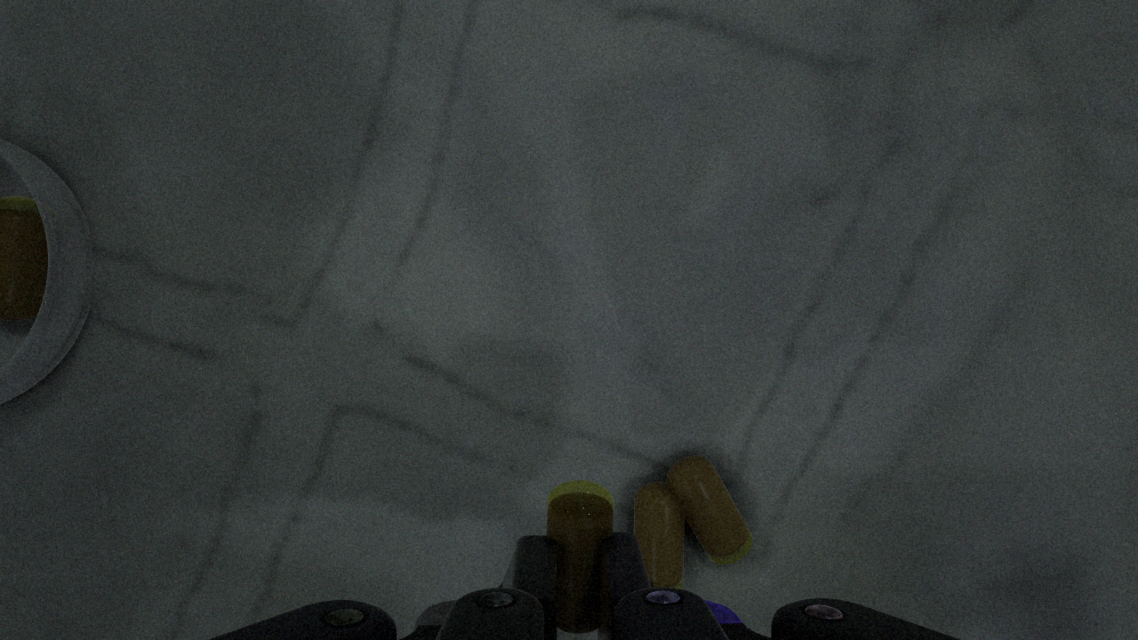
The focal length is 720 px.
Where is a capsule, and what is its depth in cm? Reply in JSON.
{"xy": [720, 548], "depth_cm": 17.1}
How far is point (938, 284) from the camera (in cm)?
16.5
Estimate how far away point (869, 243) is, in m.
0.167
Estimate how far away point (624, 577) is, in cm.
10.7
